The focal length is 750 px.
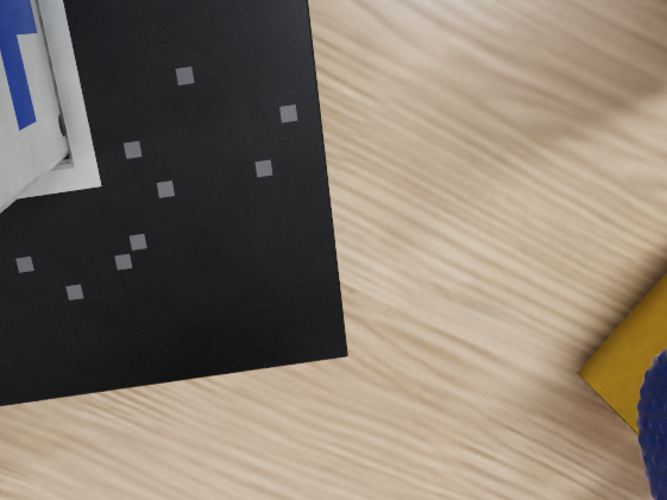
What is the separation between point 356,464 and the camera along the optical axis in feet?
0.910

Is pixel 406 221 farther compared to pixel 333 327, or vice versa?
pixel 406 221

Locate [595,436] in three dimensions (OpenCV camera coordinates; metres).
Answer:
(0.095, 0.069, 0.287)

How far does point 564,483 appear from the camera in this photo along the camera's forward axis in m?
0.292

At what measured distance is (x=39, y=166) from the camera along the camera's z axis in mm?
96

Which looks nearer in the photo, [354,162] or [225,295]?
[225,295]

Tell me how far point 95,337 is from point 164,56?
4.8 cm

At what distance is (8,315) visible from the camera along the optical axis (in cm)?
11.9

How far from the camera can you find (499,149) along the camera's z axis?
0.249m

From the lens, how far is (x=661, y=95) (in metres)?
0.251

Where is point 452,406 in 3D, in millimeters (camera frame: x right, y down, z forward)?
(42, 57, 275)

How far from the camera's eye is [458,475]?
11.20 inches

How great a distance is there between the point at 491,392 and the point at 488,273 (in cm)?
4.6

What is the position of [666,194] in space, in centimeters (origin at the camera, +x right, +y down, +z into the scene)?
(10.9, -1.8, 26.2)

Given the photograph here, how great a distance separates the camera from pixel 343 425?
0.272 m

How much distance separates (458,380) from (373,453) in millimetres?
41

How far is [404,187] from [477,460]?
0.109 meters

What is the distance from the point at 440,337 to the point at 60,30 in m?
0.188

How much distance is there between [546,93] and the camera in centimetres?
24.6

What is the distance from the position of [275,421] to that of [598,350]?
0.116 m
